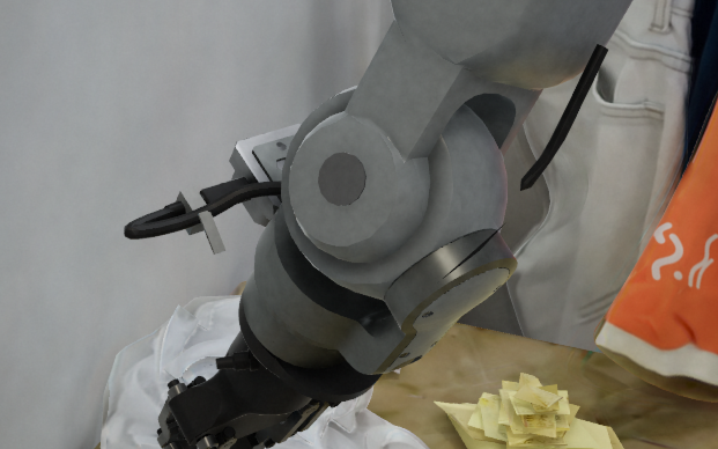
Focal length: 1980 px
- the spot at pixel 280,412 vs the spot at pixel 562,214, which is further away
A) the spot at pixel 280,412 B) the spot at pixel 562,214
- B
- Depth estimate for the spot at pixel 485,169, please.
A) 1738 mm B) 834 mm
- B
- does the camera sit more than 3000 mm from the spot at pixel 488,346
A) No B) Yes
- A
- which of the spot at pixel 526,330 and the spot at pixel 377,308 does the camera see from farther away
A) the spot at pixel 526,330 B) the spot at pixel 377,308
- A
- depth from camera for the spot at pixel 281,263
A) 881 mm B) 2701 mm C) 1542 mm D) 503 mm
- A
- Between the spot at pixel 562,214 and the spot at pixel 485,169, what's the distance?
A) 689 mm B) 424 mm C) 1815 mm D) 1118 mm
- A
